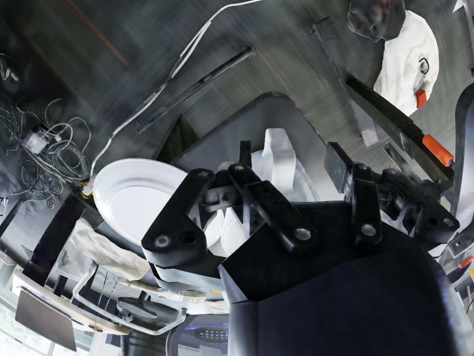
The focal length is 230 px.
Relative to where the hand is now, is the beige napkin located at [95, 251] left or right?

left

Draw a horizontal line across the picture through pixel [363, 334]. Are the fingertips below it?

no

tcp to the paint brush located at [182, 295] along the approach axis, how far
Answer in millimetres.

91 millimetres

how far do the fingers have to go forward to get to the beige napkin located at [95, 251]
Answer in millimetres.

83 millimetres

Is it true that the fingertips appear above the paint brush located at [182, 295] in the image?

yes

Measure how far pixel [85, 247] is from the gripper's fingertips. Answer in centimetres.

42.5 centimetres

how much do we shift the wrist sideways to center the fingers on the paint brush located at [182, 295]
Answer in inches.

left: 6.6 inches

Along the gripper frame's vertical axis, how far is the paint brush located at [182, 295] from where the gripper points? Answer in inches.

down: 15.4 inches

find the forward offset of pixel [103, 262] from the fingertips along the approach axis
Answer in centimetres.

7.5 centimetres

